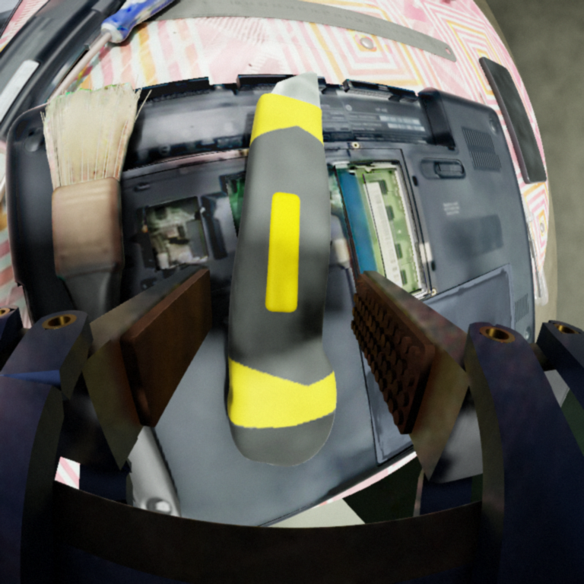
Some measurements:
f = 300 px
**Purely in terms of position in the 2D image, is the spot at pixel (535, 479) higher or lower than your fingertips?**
Lower

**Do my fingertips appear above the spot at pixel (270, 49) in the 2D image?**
No

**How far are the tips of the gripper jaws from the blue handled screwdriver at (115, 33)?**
~17 cm

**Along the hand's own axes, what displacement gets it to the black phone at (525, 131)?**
Right: 28 cm / up: 14 cm / forward: 19 cm

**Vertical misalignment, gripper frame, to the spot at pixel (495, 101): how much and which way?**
Up: 17 cm

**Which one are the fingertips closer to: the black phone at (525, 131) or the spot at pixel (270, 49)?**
The spot at pixel (270, 49)

